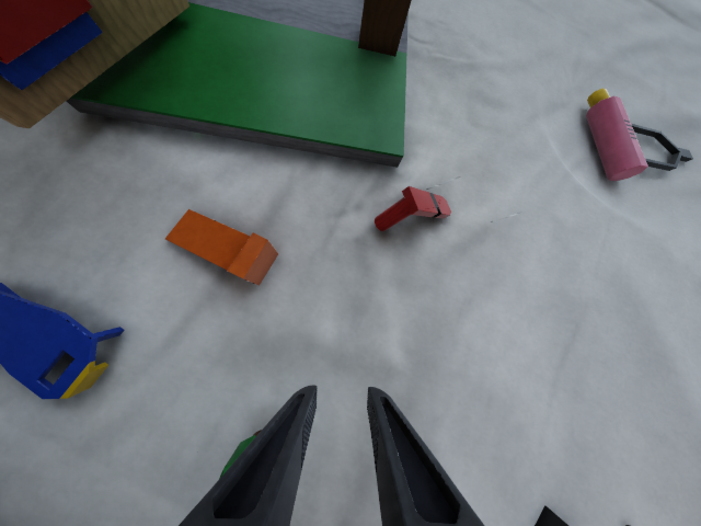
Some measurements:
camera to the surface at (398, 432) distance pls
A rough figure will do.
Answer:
6 cm
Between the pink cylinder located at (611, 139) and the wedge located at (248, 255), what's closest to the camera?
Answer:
the wedge
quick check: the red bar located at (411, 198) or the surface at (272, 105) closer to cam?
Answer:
the red bar located at (411, 198)
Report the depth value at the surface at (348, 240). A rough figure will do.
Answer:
16 cm
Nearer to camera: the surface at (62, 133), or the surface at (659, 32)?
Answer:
the surface at (62, 133)
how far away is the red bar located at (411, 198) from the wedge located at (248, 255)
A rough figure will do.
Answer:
11 cm
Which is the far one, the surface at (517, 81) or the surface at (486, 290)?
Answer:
the surface at (517, 81)
